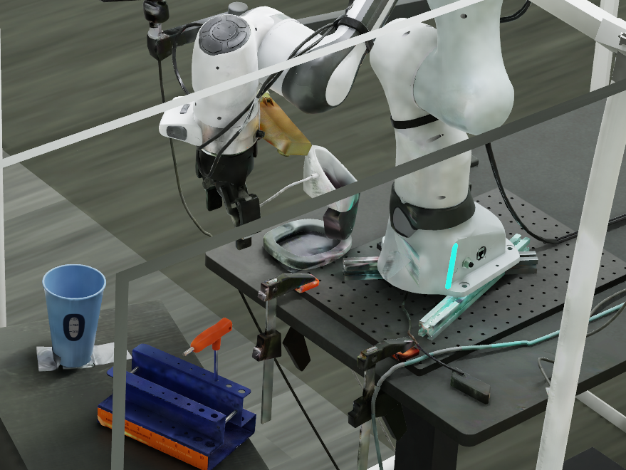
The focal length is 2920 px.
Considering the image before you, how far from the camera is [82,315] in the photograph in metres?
4.178

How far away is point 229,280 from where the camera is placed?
4.472 metres

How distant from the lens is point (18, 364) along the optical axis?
13.912 feet

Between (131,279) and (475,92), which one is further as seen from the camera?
(475,92)

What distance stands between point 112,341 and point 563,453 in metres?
0.867

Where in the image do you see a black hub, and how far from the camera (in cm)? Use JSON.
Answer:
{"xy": [461, 380], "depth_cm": 421.8}

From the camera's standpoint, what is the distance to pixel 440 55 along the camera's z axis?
13.683 ft

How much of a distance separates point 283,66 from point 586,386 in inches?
68.54

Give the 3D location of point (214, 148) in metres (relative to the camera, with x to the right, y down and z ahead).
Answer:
(-0.131, -0.115, 3.896)

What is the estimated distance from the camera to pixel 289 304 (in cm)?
439.6

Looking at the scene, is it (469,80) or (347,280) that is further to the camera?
(347,280)

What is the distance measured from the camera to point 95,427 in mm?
4124

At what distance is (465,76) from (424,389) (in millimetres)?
458

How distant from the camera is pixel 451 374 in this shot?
4.260 meters

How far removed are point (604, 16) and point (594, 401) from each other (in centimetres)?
257.8

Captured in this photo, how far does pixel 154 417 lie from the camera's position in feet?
13.444

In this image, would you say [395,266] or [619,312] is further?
[395,266]

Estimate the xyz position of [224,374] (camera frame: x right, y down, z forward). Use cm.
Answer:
(-17.9, 28.2, 591.6)

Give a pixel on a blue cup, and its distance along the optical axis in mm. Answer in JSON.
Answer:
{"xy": [70, 317], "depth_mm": 4176}

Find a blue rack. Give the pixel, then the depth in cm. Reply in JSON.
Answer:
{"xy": [209, 419], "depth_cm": 402.3}
